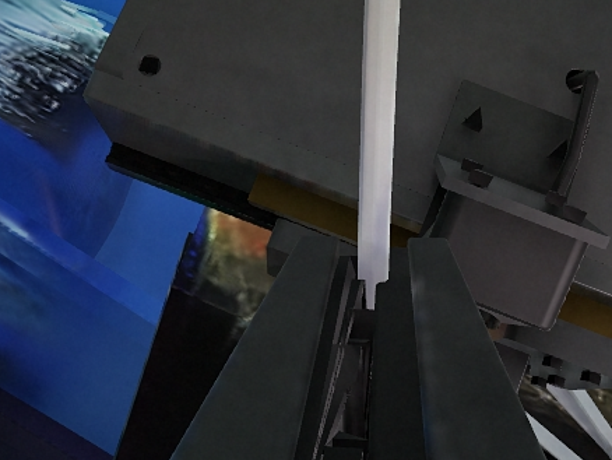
Q1. Along the viewing direction, how far away is the surface at (21, 168) in m? Tell me briefly.
A1. 0.539 m from the camera.

Q2. how far away is the surface at (238, 90) from the camera in this shot
Give it in m. Tell me briefly.
A2. About 0.162 m.

Q3. Camera-to-surface at (573, 262) range in m? Answer in a sentence.
A3. The surface at (573, 262) sits about 0.127 m away.

Q4. I want to know how far the surface at (122, 344) is from the camera. Give it in m. Tell me briefly.
A4. Depth: 0.443 m.

Q5. How far away from the viewer does the surface at (405, 94) sit in m? Answer in a sentence.
A5. It's roughly 0.163 m from the lens.

Q6. Order the surface at (541, 115) and the surface at (108, 28) by distance to the camera: which is closest? Answer in a sentence.
A6. The surface at (541, 115) sits closer.

